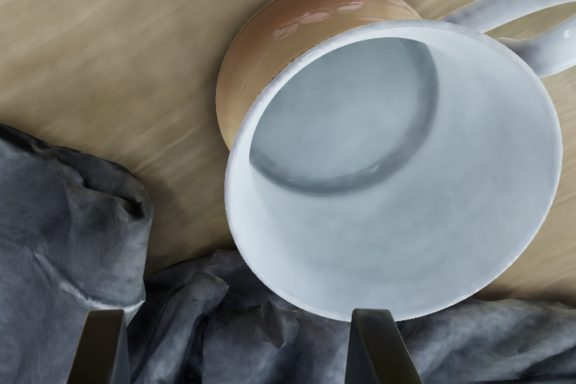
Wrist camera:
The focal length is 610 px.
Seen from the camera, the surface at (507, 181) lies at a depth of 18.3 cm.
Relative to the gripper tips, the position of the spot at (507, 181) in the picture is higher.
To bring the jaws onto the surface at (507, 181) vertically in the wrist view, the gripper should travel 0.8 cm up.
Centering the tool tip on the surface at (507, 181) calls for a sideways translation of 8.4 cm to the right.
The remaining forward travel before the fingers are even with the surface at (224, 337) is 8.9 cm.
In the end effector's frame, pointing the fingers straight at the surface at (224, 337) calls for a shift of 0.1 cm to the right and 7.1 cm down.
